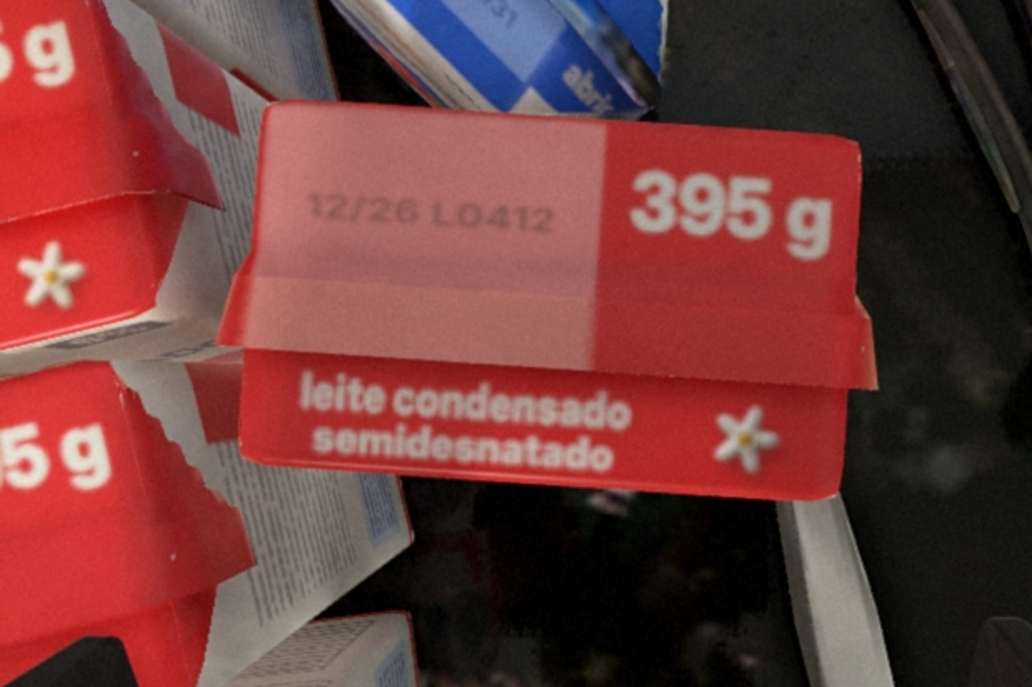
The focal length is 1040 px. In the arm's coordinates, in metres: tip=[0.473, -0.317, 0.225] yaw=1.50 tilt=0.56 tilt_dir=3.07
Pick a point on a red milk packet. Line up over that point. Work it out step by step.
Red milk packet: pixel (422, 250)
Where the gripper would land: (602, 495)
Error right in the picture ≈ -0.016 m
Error up in the picture ≈ 0.040 m
Picture right, in the arm's axes = (cos(yaw), sin(yaw)) = (cos(1.50), sin(1.50)) = (0.071, 0.997)
Picture up, in the arm's axes = (-sin(yaw), cos(yaw)) = (-0.997, 0.071)
Move = error right · picture right + error up · picture up = -0.016 · (0.071, 0.997) + 0.040 · (-0.997, 0.071) = (-0.041, -0.013) m
Goal = tip + move = (0.473, -0.317) + (-0.041, -0.013) = (0.432, -0.330) m
Distance to move = √((-0.041)² + (-0.013)²) = 0.043 m
Lined up already (within 0.02 m)? 0.043 ≥ 0.02, so no
